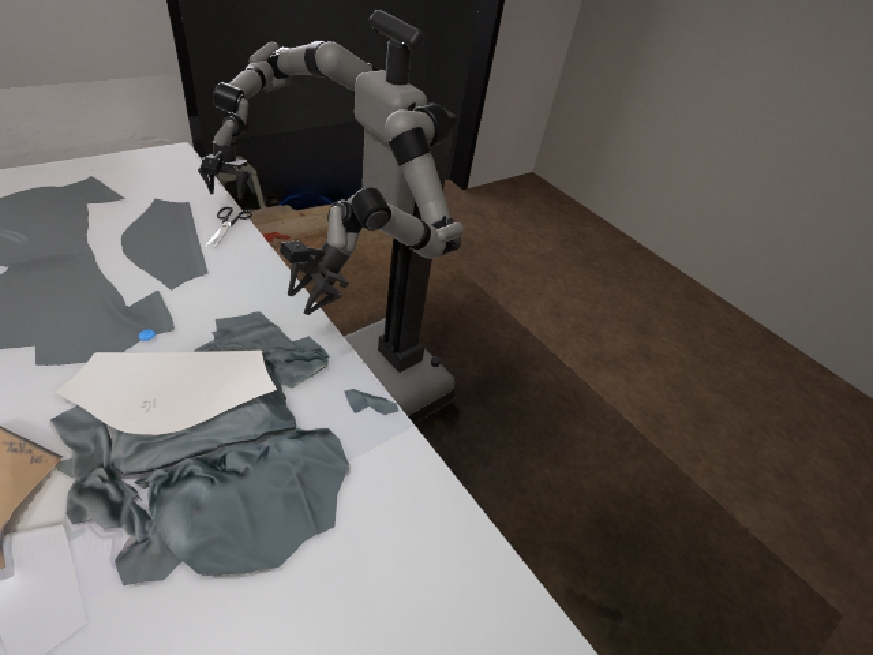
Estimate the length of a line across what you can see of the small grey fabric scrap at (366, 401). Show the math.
True size: about 10.2 cm
Opposite edges: (348, 400), (395, 403)
Apparent size = sqrt((395 - 348)^2 + (403 - 400)^2) = 47 px
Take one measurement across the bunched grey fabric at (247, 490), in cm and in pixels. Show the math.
True size: about 23.8 cm
Opposite edges: (232, 444), (273, 567)
Apparent size = sqrt((273 - 232)^2 + (567 - 444)^2) = 130 px
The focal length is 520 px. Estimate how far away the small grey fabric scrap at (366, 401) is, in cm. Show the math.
Distance from the camera = focal length * true size / apparent size = 520 * 10.2 / 47 = 112.9 cm
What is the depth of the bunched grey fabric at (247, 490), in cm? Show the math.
Distance from the camera = focal length * true size / apparent size = 520 * 23.8 / 130 = 95.2 cm
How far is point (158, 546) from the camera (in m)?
0.835
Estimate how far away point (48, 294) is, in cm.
121.0
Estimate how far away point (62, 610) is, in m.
0.765
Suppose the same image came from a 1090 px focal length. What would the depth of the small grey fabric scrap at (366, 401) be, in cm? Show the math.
Distance from the camera = focal length * true size / apparent size = 1090 * 10.2 / 47 = 236.6 cm
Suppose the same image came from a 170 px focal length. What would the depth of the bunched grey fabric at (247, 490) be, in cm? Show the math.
Distance from the camera = focal length * true size / apparent size = 170 * 23.8 / 130 = 31.1 cm
